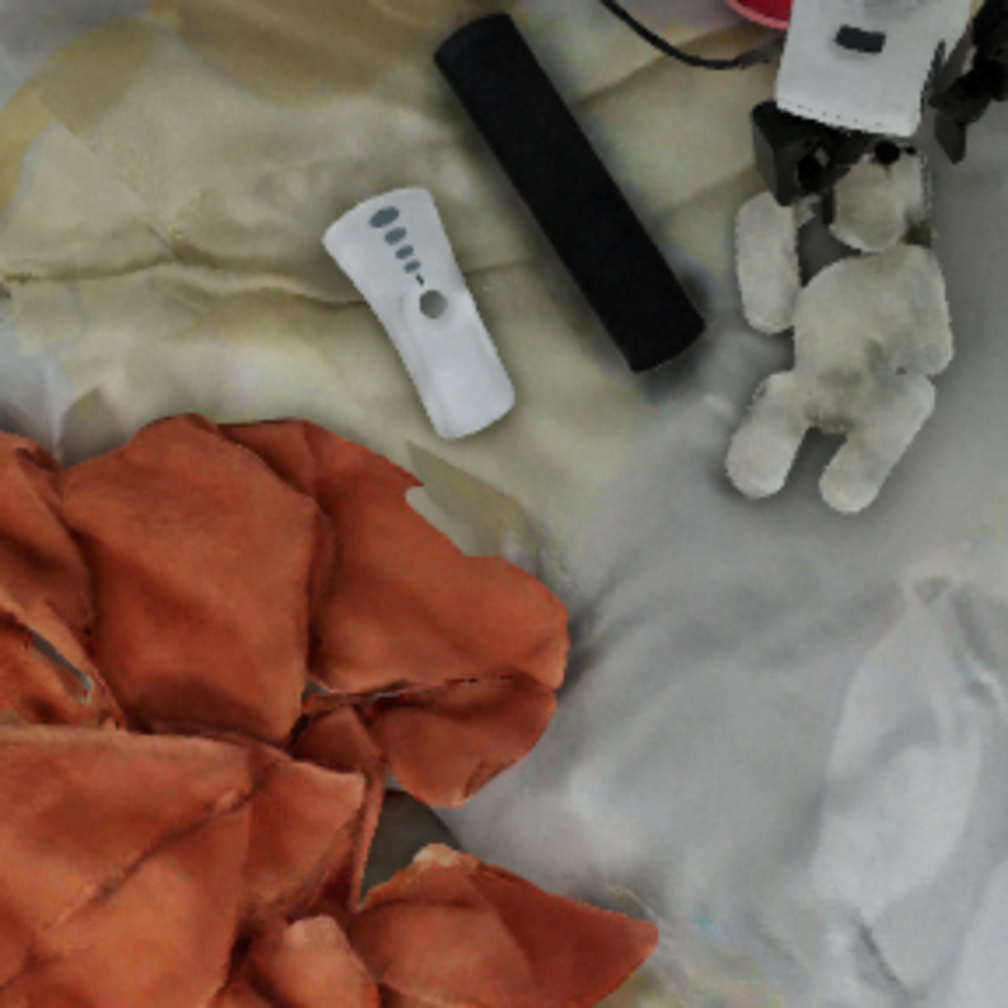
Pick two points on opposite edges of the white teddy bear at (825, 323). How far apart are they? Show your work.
Physical size ≈ 10.8 cm
Endpoints: (749, 320), (948, 329)
Size in the image = √((948 - 749)² + (329 - 320)²) = 199 px
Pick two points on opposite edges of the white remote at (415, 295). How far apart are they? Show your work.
Physical size ≈ 13.3 cm
Endpoints: (367, 200), (481, 426)
Size in the image = √((481 - 367)² + (426 - 200)²) = 253 px
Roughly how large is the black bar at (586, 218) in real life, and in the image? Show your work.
Physical size ≈ 21.4 cm
Endpoints: (462, 24), (675, 358)
Size in the image = √((675 - 462)² + (358 - 24)²) = 396 px
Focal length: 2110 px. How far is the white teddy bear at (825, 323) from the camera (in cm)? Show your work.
Distance from the camera = focal length × physical size / size in the image = 2110 × 10.8 / 199 = 114.5 cm
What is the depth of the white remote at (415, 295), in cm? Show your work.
Distance from the camera = focal length × physical size / size in the image = 2110 × 13.3 / 253 = 110.9 cm
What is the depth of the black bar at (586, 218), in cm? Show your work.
Distance from the camera = focal length × physical size / size in the image = 2110 × 21.4 / 396 = 114.0 cm
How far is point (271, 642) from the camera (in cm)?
107.4
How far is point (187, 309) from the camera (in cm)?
111.6
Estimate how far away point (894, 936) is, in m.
1.125
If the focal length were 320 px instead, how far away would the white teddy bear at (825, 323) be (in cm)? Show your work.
Distance from the camera = focal length × physical size / size in the image = 320 × 10.8 / 199 = 17.4 cm
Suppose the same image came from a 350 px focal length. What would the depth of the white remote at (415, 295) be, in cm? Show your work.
Distance from the camera = focal length × physical size / size in the image = 350 × 13.3 / 253 = 18.4 cm
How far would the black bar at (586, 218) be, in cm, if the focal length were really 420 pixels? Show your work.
Distance from the camera = focal length × physical size / size in the image = 420 × 21.4 / 396 = 22.7 cm
